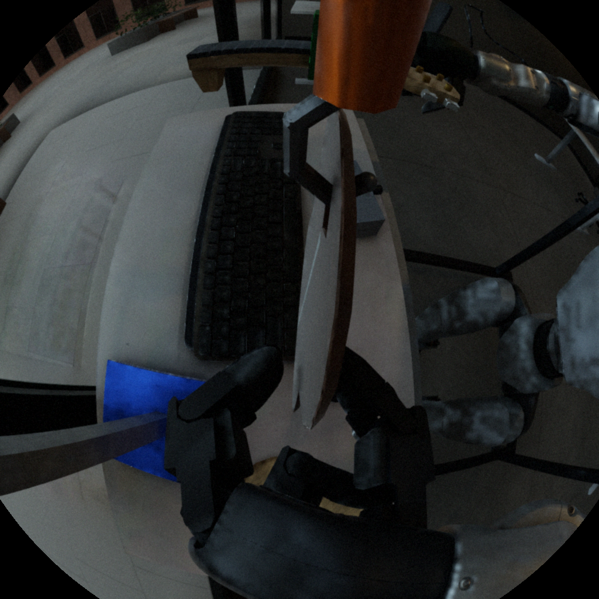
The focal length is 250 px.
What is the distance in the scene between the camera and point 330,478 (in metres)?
0.100

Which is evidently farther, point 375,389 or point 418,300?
point 418,300

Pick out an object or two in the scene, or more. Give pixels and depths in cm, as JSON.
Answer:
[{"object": "guitar back plate", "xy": [329, 223], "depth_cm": 5.4}]

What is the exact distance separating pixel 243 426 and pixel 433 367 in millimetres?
1107

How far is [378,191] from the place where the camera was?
286 mm

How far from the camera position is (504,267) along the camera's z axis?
3.037ft

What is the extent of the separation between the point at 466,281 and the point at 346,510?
4.177 ft

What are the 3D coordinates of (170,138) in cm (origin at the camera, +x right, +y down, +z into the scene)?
(-24.6, -30.8, 35.9)

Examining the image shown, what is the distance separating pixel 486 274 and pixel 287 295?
3.982 feet

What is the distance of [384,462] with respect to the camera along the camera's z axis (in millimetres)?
76

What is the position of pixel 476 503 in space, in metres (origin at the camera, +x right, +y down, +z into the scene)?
(0.946, 1.090, 0.757)

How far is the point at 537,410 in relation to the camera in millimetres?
898

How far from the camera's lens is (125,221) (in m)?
0.302

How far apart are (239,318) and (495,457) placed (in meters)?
1.288

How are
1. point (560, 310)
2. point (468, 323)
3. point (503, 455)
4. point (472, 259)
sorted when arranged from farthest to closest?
point (472, 259), point (503, 455), point (468, 323), point (560, 310)

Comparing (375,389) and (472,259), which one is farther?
(472,259)

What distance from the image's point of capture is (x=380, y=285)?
0.285 metres

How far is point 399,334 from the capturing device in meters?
0.269
